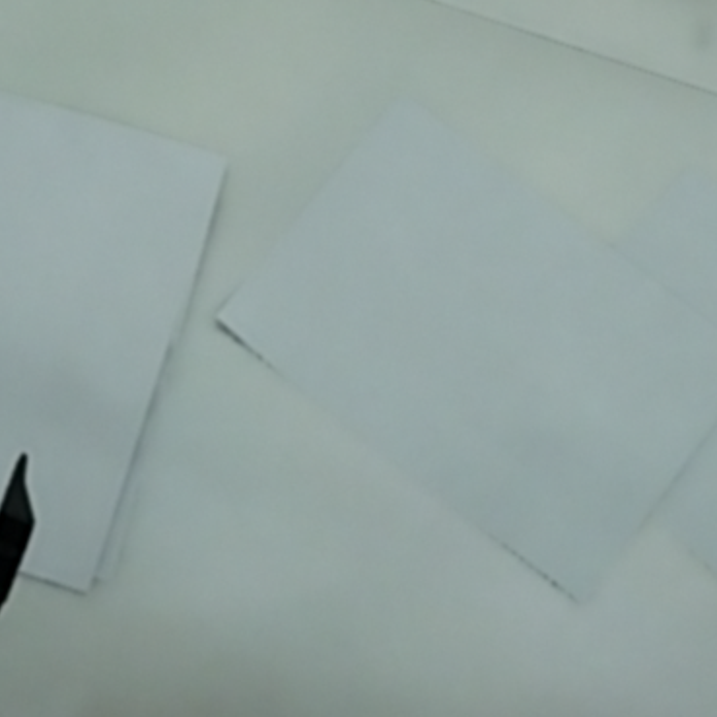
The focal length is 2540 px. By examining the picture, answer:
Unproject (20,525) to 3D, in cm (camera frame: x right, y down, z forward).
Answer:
(-17.7, 8.8, 132.7)

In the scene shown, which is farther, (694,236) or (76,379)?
(694,236)

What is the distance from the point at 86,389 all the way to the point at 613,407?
1.128 ft

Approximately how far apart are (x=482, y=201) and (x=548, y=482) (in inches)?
7.76

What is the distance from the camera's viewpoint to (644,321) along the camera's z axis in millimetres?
1691

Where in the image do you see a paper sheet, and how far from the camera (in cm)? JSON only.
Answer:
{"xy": [189, 218], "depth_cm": 165.5}

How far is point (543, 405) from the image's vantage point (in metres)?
1.657

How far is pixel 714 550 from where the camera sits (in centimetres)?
165.1

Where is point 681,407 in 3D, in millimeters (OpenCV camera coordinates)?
(211, 32, 1676)

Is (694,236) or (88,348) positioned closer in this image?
(88,348)

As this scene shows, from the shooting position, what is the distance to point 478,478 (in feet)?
5.371

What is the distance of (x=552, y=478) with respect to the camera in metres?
1.644

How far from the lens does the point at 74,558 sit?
5.152 ft

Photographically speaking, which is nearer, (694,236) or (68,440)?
(68,440)

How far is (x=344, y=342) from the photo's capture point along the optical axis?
1650 mm

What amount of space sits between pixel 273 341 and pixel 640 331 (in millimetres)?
246

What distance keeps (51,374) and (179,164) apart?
169 millimetres

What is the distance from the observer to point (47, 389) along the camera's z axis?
160.0 centimetres
